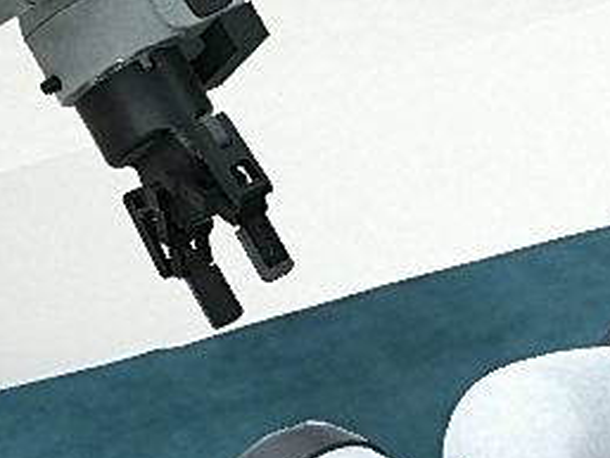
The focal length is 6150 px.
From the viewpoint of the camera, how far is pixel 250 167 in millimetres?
3724

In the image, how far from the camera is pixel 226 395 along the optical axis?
392.5 cm

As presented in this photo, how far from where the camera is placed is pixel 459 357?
3.943m

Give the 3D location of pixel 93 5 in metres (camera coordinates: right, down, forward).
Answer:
(-0.129, -0.136, 3.753)

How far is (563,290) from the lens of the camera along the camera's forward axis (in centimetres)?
399.3

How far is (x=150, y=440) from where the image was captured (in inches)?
153.25

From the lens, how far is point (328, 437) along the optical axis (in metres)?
2.975

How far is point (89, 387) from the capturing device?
393.9 cm

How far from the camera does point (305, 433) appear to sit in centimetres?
297.7

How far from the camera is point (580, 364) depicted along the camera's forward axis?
297.1 centimetres
